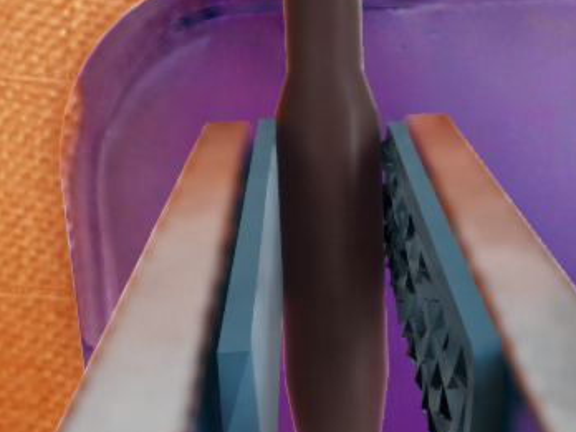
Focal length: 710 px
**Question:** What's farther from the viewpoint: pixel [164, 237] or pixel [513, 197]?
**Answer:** Pixel [513, 197].

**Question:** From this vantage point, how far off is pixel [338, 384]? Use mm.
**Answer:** Roughly 86 mm.

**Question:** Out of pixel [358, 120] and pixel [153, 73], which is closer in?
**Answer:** Pixel [358, 120].

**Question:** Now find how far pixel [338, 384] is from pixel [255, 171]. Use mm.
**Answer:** Roughly 30 mm.

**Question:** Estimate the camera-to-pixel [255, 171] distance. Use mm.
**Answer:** Roughly 74 mm.

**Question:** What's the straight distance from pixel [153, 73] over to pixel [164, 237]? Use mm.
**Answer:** Roughly 81 mm.

